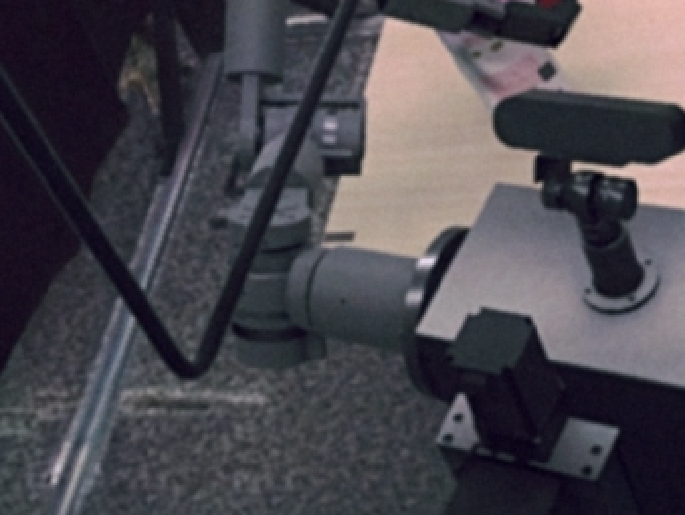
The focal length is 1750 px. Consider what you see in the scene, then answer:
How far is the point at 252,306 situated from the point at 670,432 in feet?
1.51

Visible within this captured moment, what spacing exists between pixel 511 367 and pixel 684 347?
0.696 feet

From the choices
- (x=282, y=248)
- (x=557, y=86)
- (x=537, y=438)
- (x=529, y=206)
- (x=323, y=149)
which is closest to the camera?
(x=537, y=438)

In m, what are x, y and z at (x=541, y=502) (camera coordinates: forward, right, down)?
(1.336, 0.151, 0.185)

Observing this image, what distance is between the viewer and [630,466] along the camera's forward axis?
152.9 cm

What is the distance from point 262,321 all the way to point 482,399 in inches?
18.06

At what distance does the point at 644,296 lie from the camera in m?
1.46

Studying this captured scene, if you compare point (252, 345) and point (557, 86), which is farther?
point (557, 86)

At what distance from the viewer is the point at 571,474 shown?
1331mm

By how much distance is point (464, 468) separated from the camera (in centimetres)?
137.5

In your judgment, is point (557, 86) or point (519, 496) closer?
point (519, 496)

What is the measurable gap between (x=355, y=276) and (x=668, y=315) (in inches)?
13.24

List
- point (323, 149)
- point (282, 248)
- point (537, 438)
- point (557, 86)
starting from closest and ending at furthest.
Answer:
point (537, 438) → point (282, 248) → point (323, 149) → point (557, 86)

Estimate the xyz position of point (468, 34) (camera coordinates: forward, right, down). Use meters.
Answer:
(2.254, 0.163, -0.288)

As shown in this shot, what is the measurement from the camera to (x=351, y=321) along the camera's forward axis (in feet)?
5.45

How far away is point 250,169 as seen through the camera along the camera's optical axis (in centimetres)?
201.9

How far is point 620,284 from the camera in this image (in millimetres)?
1454

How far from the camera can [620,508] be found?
1369 mm

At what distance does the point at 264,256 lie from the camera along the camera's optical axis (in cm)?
171.9

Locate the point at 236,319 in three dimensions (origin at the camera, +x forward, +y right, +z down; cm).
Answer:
(174.7, -10.6, 6.2)

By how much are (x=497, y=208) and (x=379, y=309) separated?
0.15 metres

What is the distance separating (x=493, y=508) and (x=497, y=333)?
5.71 inches

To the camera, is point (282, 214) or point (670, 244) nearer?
point (670, 244)
